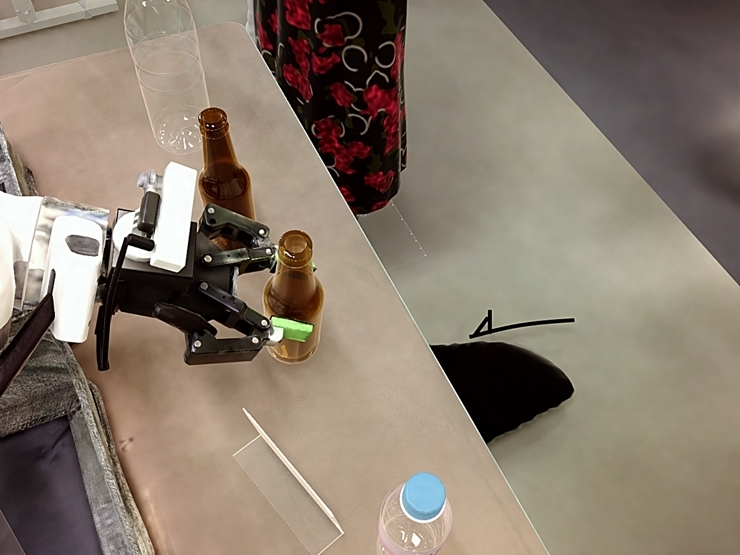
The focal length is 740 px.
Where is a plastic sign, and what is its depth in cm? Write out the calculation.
Pixel: (257, 461)
Endpoints: (249, 443), (330, 544)
Span in the image = sqrt((330 - 249)^2 + (544 - 443)^2) = 129 px
Physical span: about 12.1 cm
Depth = focal length * physical span / span in the image = 740 * 12.1 / 129 = 69.4 cm
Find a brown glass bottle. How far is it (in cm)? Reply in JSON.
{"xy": [233, 189], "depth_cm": 72.7}
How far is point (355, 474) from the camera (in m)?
0.687
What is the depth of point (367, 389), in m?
0.737
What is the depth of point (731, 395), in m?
1.712
